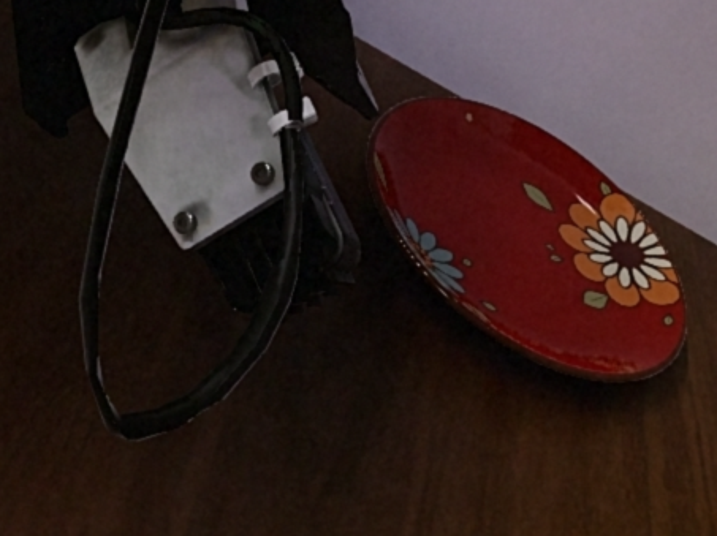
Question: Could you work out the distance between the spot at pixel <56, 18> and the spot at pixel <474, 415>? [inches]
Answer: roughly 7.9 in

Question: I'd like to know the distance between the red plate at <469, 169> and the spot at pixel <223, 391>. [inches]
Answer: roughly 10.4 in

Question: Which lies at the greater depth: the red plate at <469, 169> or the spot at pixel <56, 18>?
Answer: the red plate at <469, 169>

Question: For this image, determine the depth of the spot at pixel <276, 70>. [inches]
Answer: roughly 10.3 in

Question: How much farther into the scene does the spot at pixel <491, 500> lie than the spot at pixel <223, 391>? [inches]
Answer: roughly 4.7 in

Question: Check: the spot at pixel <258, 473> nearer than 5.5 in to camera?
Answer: no

